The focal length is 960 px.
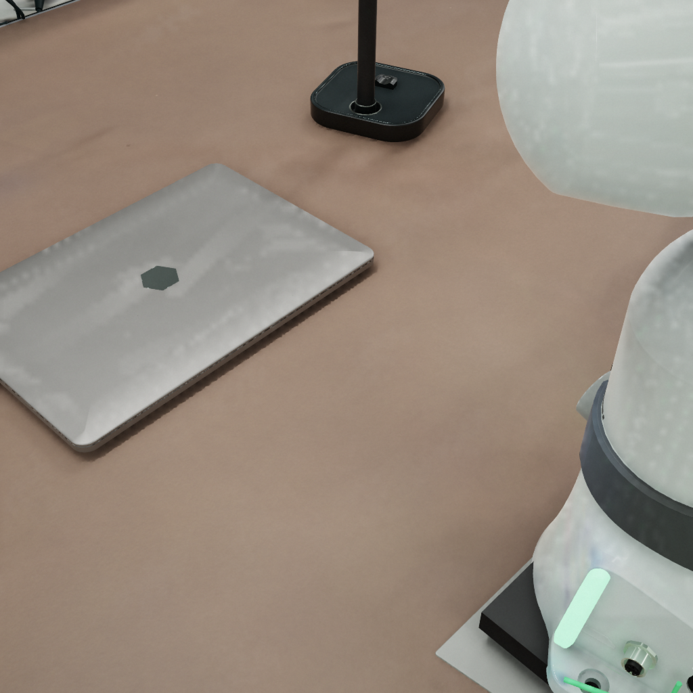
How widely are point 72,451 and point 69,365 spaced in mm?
73

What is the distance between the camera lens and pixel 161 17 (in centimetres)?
119.7

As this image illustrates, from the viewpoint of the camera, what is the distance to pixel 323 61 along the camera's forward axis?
111.1 centimetres

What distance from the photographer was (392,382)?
0.730m

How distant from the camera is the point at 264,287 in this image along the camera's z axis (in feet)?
2.580

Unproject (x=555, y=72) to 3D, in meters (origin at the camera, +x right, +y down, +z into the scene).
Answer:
(0.067, -0.088, 0.308)

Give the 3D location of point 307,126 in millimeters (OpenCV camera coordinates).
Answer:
(-41, -229, 1004)

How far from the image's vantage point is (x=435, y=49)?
1.135 metres

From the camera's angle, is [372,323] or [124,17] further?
[124,17]

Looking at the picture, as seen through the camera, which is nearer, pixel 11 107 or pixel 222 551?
pixel 222 551

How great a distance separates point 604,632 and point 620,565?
0.053 meters

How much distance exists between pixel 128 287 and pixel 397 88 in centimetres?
40.3

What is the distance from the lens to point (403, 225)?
0.877 metres

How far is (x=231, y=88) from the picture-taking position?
1.065 meters

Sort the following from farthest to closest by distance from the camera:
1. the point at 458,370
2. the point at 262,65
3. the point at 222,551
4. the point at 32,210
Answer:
the point at 262,65 > the point at 32,210 > the point at 458,370 > the point at 222,551

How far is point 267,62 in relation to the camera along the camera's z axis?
110.9 cm

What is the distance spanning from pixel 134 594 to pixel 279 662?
10.3 cm
